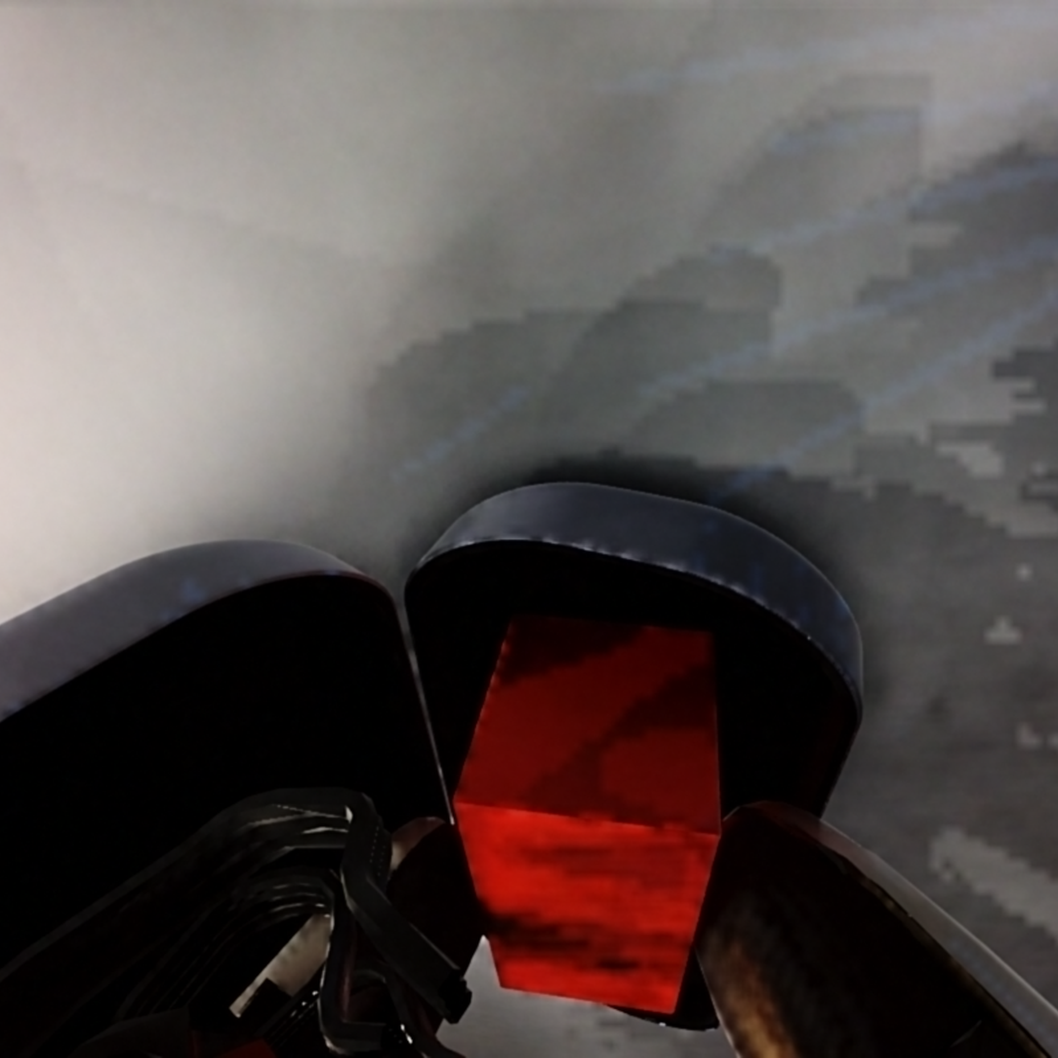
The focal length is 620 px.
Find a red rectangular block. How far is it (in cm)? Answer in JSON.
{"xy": [602, 710], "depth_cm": 7.6}
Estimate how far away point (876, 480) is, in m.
0.090
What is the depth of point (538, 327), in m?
0.083
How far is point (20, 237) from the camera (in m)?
0.084
